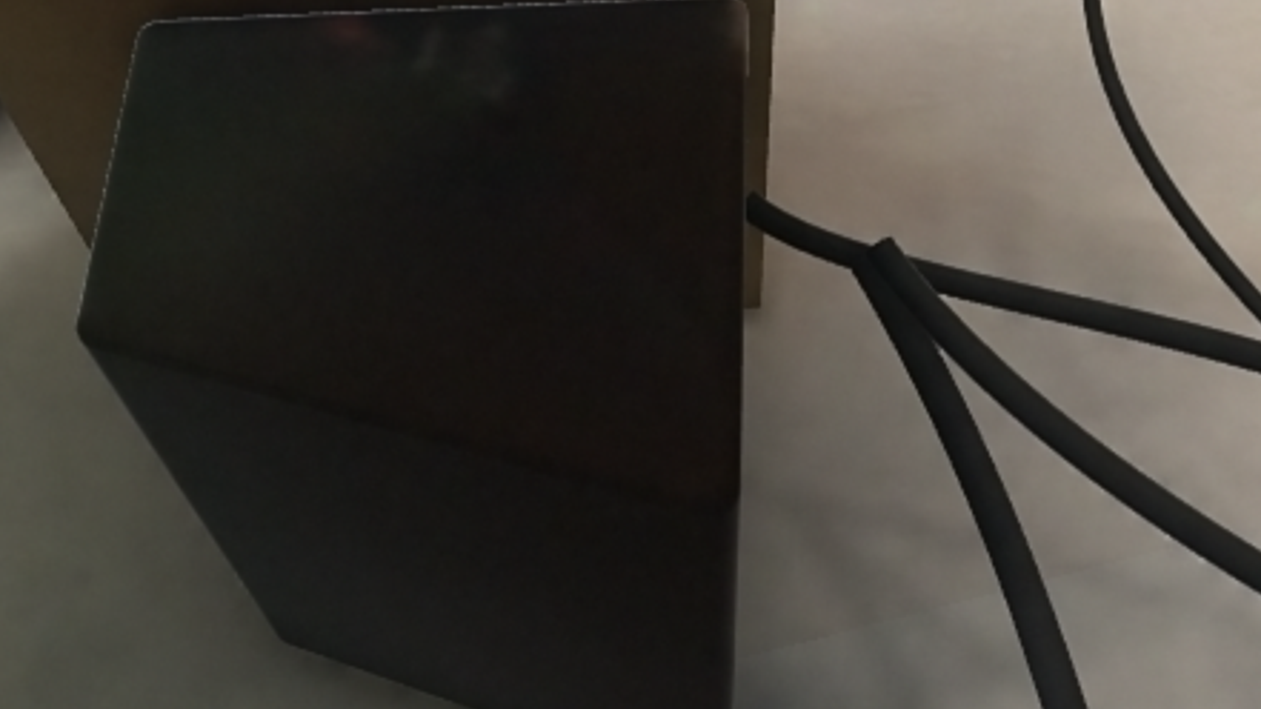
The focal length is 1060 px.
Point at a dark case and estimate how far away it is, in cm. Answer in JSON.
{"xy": [476, 384], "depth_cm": 16.5}
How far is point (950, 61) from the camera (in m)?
0.416
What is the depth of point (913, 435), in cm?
29.8
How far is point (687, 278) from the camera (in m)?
0.178
